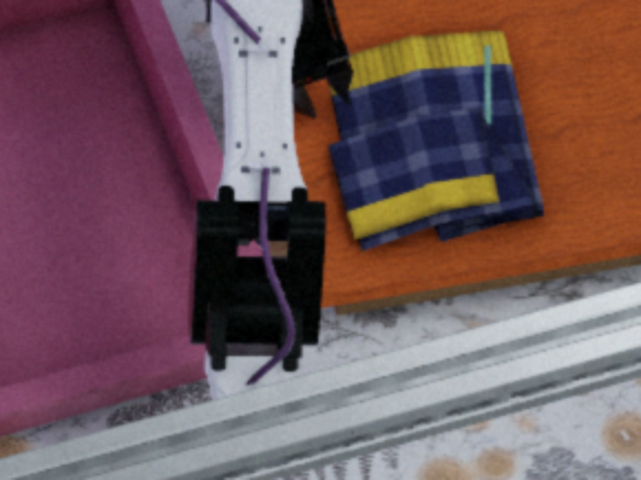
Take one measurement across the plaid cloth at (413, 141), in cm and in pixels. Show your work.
True span ~ 15.1 cm
Edge pixels: (331, 160), (523, 117)
Span in pixels = sqrt((523 - 331)**2 + (160 - 117)**2) = 197 px
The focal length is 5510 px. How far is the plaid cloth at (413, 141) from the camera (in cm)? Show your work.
Depth = focal length * true span / span in pixels = 5510 * 15.1 / 197 = 422.3 cm
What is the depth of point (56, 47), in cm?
433.2
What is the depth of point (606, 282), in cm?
424.5
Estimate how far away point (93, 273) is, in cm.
422.4
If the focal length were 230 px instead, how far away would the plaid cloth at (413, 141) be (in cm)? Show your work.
Depth = focal length * true span / span in pixels = 230 * 15.1 / 197 = 17.6 cm
